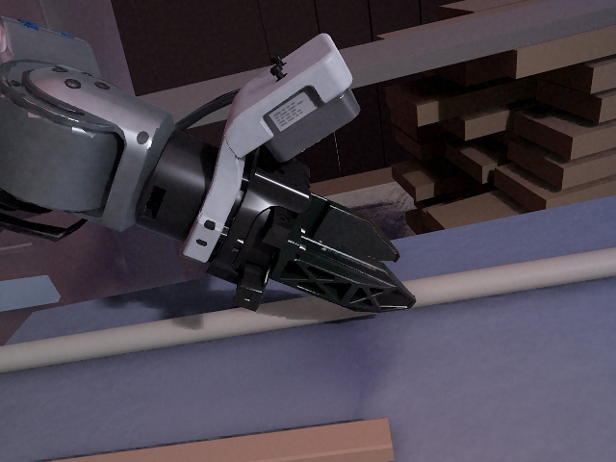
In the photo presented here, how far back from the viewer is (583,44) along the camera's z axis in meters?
0.76

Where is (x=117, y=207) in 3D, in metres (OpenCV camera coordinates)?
(-0.082, -0.010, 0.203)

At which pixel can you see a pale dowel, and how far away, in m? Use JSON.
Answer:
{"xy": [179, 333], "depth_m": 0.266}

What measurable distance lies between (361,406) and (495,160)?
1.00 m

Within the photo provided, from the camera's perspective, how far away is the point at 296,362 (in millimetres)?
247

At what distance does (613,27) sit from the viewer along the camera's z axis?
76.0cm

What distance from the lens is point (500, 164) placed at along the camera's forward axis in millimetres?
1080

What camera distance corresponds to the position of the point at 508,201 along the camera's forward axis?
103.7 centimetres

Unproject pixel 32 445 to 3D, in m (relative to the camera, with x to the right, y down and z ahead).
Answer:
(-0.136, 0.106, 0.234)

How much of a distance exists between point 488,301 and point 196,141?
17.7 cm

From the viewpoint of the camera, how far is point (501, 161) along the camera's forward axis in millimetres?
1078

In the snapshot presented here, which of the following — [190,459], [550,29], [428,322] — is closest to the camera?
[190,459]

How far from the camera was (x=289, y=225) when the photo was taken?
0.20m

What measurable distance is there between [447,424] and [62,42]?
9.86 inches

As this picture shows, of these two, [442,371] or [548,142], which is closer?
[442,371]

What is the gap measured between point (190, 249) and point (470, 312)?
0.15 meters

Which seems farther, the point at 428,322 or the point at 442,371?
the point at 428,322

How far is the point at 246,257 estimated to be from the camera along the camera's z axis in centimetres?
21.4
